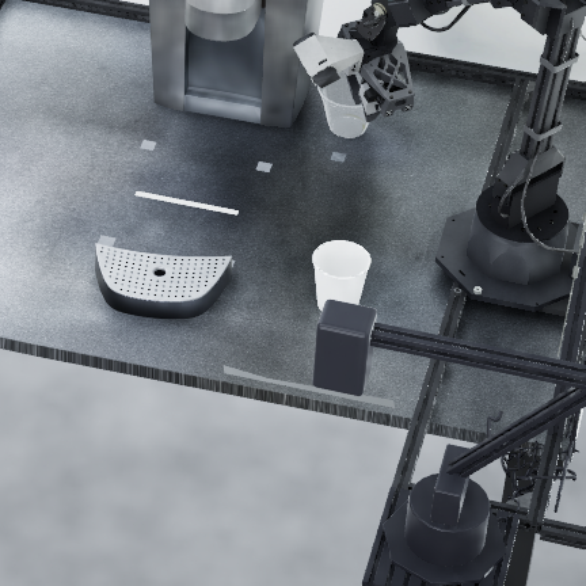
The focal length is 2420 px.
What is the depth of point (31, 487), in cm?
400.9
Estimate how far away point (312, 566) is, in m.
3.875
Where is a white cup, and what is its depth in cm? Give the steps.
Pixel: (342, 267)
Opposite edges: (314, 276), (367, 270)
Span in pixels = sqrt((367 - 314)**2 + (276 - 270)**2) = 53 px
True span ~ 7.0 cm
Distance = focal length * true span / span in pixels = 2420 * 7.0 / 53 = 319.6 cm
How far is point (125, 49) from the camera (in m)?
3.669
